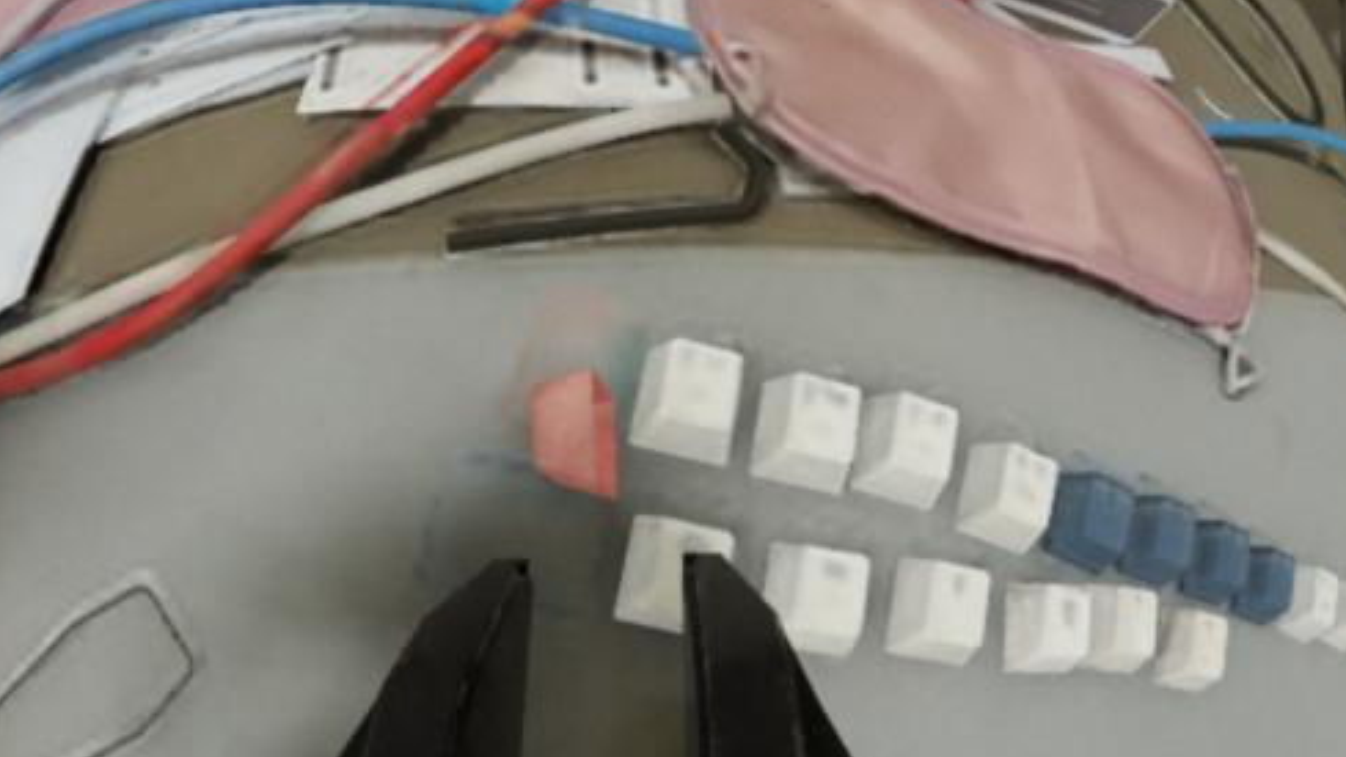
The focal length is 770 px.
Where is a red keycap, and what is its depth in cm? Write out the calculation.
Pixel: (557, 411)
Endpoints: (573, 371), (573, 486)
Apparent span = 486 - 371 = 115 px
True span ≈ 1.8 cm
Depth = focal length · true span / apparent span = 770 · 1.8 / 115 = 12.1 cm
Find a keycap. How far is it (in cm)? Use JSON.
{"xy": [1096, 524], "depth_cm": 13.9}
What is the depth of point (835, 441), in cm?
13.1
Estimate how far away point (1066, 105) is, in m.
0.17
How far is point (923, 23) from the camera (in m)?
0.16
